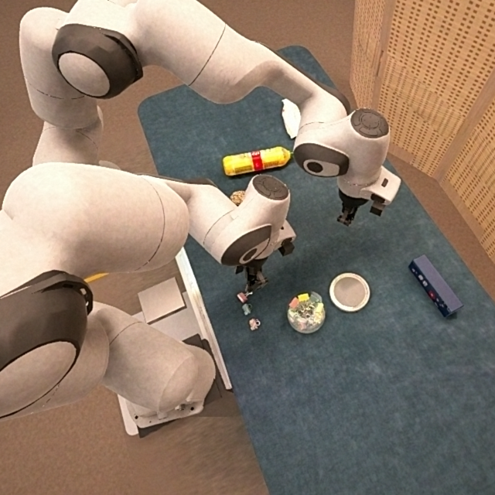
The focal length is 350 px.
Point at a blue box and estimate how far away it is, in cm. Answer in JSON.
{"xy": [421, 265], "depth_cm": 92.8}
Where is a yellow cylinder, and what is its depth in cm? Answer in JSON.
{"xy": [236, 162], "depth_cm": 110.2}
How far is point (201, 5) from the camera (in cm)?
51.5
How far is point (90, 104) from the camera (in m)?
0.66
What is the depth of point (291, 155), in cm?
112.9
